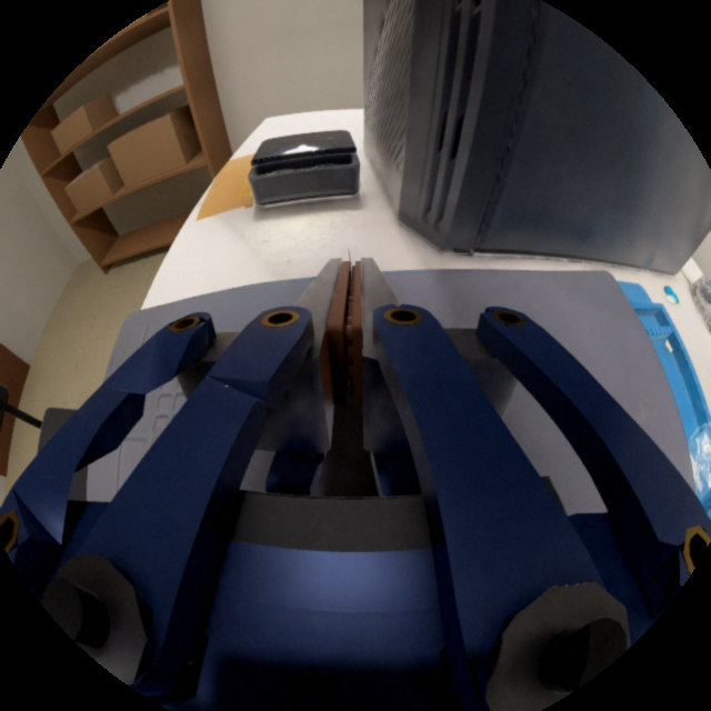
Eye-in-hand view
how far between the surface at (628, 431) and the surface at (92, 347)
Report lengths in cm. approx 184.5 cm
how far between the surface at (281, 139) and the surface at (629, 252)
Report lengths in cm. approx 29.7 cm
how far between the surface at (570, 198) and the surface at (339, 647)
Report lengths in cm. approx 17.9 cm
